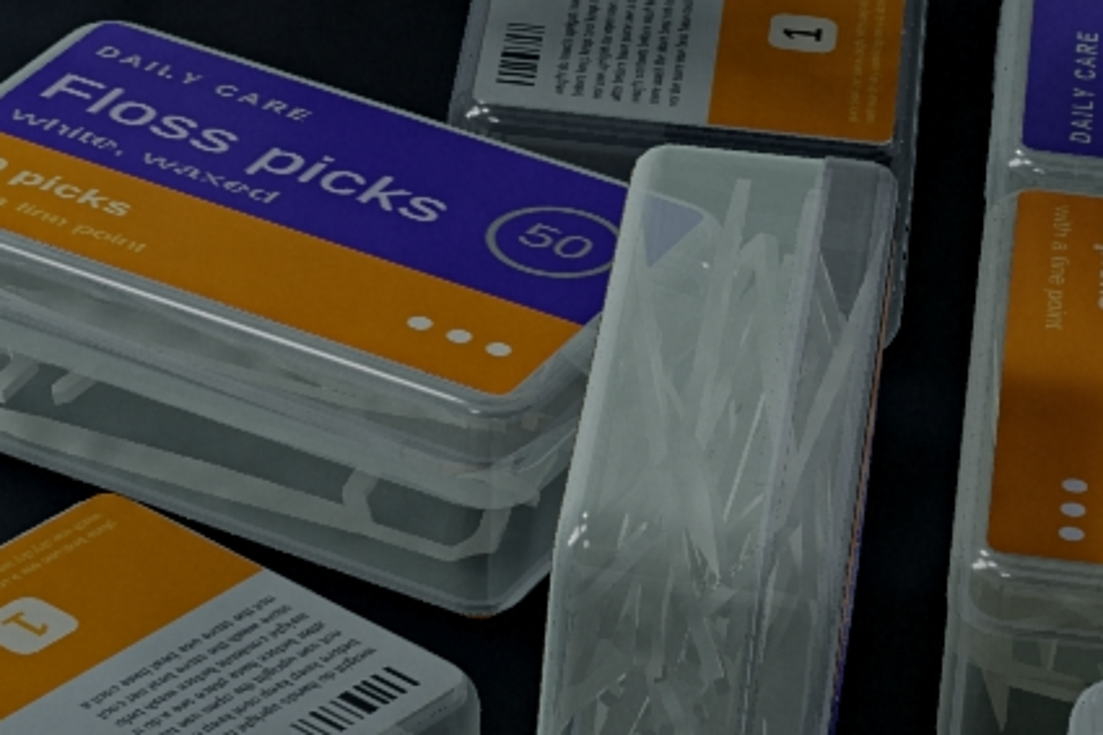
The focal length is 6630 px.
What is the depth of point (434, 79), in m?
0.85
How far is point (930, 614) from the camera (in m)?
0.75
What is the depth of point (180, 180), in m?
0.76
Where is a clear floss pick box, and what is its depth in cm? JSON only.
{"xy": [753, 323], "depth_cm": 69.0}
